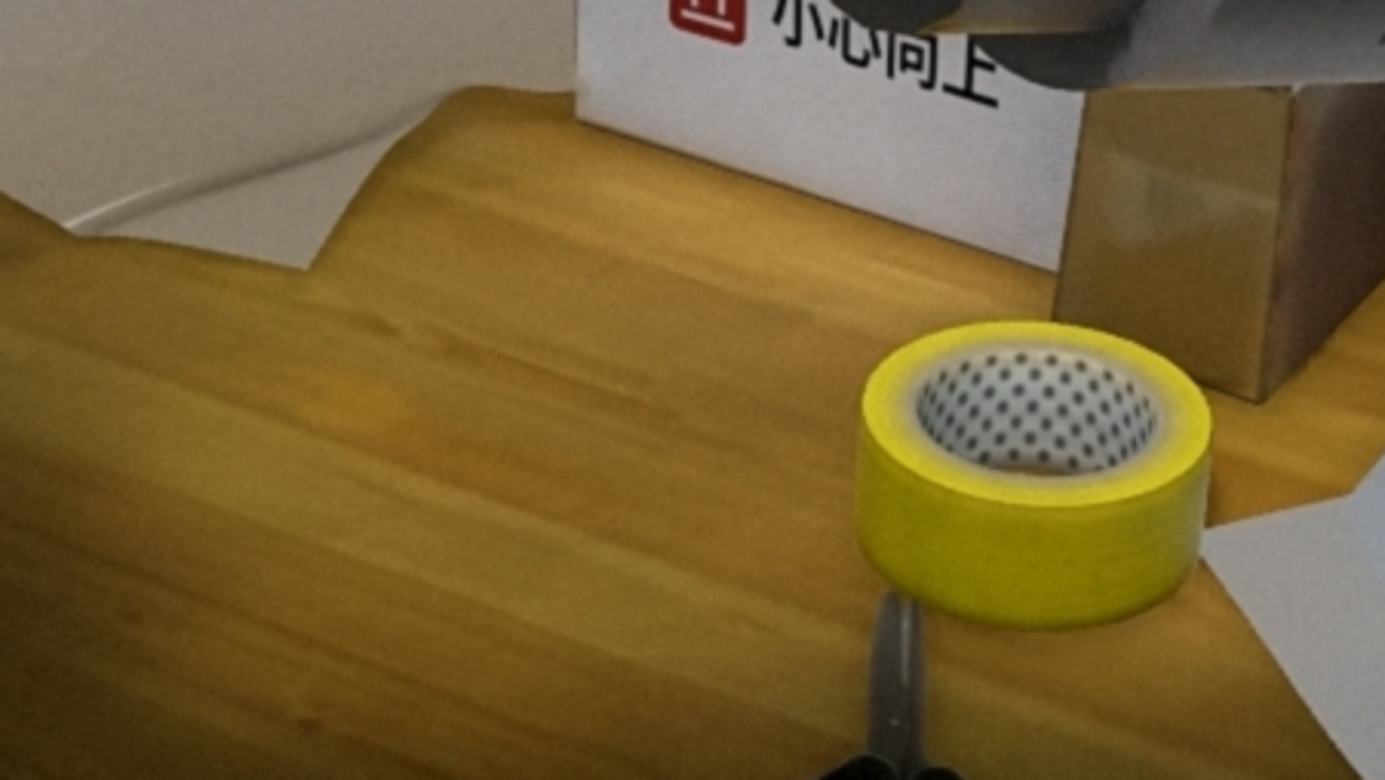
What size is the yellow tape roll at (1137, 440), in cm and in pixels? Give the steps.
True span ≈ 11.1 cm
Edge pixels: (856, 467), (1206, 486)
Span in the image = √((1206 - 856)² + (486 - 467)²) = 351 px
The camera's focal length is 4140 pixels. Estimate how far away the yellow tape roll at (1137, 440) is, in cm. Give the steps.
Depth = focal length × true span / span in the image = 4140 × 11.1 / 351 = 130.9 cm
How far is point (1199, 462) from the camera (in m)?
1.304
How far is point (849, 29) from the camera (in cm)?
149.0
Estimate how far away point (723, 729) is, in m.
1.253
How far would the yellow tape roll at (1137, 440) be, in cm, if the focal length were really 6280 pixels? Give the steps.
Depth = focal length × true span / span in the image = 6280 × 11.1 / 351 = 198.6 cm
